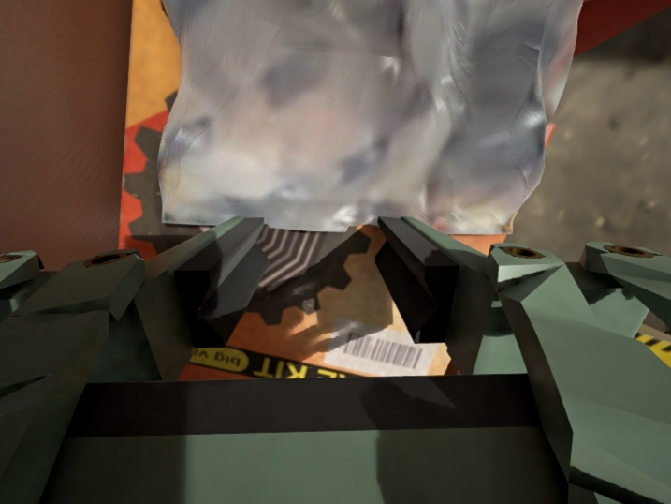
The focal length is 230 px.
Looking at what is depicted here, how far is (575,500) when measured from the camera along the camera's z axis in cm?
1.4

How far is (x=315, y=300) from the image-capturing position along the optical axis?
4.27 inches

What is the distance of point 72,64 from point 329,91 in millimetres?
82

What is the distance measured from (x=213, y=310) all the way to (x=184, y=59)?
0.084 m

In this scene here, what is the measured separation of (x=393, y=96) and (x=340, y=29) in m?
0.023

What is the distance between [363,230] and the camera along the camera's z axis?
10.1cm

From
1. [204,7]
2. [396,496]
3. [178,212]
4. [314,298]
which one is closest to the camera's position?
[396,496]

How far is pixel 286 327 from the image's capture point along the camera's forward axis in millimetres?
111

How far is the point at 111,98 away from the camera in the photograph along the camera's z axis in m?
0.084

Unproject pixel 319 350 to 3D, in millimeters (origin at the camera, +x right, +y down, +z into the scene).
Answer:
(-8, 48, 115)

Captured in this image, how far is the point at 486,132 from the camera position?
79 millimetres

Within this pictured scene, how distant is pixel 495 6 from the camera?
0.240ft

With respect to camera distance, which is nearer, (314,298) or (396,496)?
(396,496)

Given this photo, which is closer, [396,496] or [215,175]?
[396,496]

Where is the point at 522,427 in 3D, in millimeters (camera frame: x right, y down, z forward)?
(15, 14, 20)

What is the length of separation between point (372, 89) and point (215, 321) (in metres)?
0.076

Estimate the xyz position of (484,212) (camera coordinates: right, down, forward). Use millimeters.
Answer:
(58, -16, 94)

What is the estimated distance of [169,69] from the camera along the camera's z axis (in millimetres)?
83

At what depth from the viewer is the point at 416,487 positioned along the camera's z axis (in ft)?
0.054

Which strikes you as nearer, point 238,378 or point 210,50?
point 210,50

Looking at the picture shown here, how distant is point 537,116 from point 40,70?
147 mm

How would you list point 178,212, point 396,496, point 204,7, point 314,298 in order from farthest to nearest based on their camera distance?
point 314,298 > point 178,212 > point 204,7 > point 396,496

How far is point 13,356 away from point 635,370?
0.053 metres
